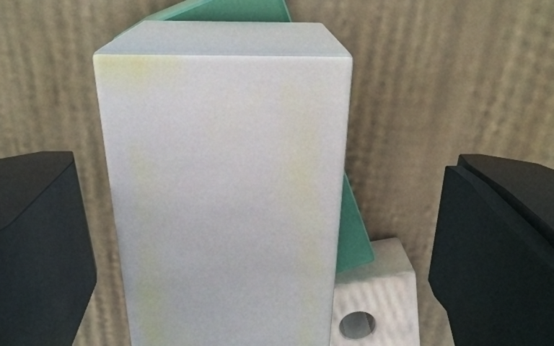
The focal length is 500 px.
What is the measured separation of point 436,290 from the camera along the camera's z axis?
0.247 ft

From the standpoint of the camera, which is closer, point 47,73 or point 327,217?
point 327,217

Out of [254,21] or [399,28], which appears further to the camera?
[399,28]

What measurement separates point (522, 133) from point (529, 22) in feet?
0.091

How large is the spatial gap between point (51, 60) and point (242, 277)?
0.076m

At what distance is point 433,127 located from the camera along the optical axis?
12.5cm

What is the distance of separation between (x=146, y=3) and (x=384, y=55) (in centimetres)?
5.6

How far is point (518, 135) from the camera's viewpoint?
0.127 m

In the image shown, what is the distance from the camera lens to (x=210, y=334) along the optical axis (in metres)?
0.074

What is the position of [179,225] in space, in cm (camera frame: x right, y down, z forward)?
(-1.3, 0.7, 6.6)

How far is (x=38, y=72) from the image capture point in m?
0.116

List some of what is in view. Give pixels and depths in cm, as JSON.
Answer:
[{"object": "natural wooden arch block", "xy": [225, 154], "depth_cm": 6.2}]

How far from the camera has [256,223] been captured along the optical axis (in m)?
0.067

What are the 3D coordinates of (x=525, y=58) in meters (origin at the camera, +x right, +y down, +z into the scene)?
(0.059, -0.027, 0.119)

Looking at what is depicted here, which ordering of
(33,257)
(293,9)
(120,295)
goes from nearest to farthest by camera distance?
(33,257) < (293,9) < (120,295)

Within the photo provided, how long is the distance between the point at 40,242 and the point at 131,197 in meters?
0.012

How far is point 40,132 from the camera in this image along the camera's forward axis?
4.79 inches

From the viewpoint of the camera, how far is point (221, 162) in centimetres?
6.3
